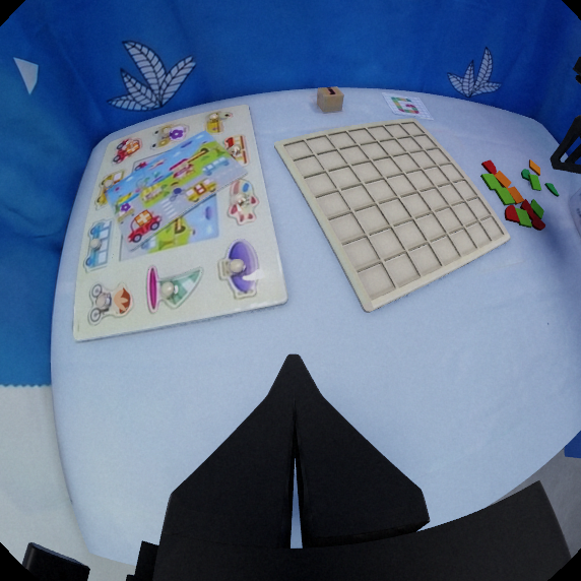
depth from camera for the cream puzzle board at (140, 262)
approx. 23.2 centimetres

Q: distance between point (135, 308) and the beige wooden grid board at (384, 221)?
approx. 25.0 centimetres

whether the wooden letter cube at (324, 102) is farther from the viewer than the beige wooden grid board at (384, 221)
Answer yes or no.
yes

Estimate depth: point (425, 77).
approx. 32.5 centimetres

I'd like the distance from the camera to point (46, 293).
approx. 22.7 centimetres

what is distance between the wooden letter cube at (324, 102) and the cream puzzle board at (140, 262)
approx. 30.0 centimetres

